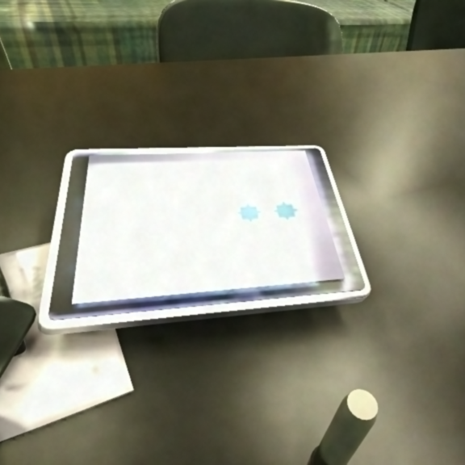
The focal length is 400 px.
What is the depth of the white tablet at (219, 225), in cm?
37.3
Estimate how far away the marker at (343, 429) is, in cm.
19.5
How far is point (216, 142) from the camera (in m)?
0.610
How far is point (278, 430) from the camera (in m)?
0.303
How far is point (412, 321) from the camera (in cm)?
39.6
